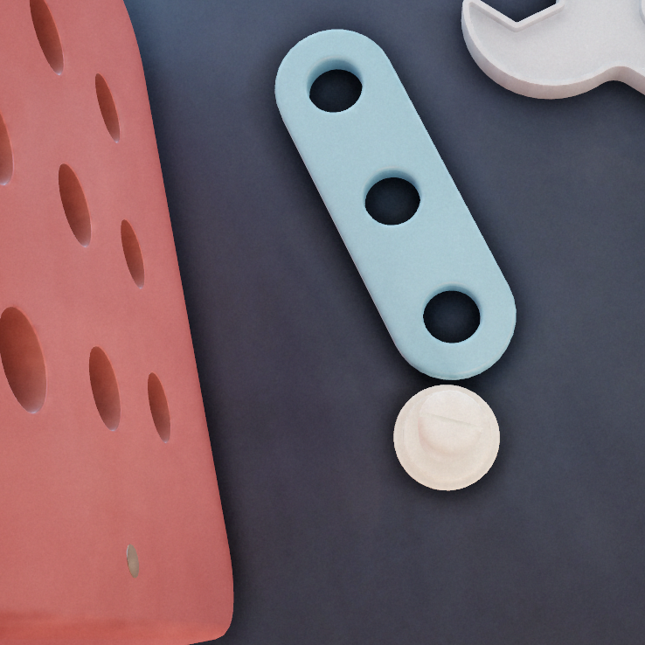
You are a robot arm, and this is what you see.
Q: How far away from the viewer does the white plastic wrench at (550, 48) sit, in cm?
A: roughly 25.2 cm
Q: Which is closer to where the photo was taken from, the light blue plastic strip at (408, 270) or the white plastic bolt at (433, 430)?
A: the white plastic bolt
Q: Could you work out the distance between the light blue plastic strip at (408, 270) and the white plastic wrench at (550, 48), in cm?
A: roughly 7.1 cm
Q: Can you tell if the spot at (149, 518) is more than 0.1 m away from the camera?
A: yes
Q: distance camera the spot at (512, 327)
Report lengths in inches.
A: roughly 9.4 in
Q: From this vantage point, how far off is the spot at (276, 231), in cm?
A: roughly 25.8 cm
